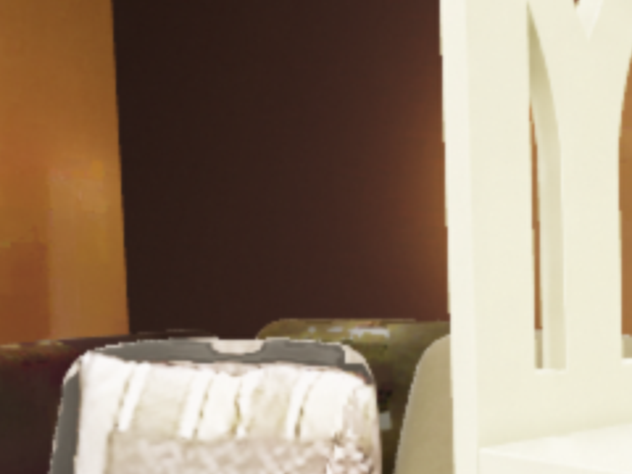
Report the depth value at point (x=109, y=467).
Depth: 178.0 centimetres.
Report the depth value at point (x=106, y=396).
Depth: 182.6 centimetres.
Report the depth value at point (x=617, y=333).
Depth: 45.3 centimetres.
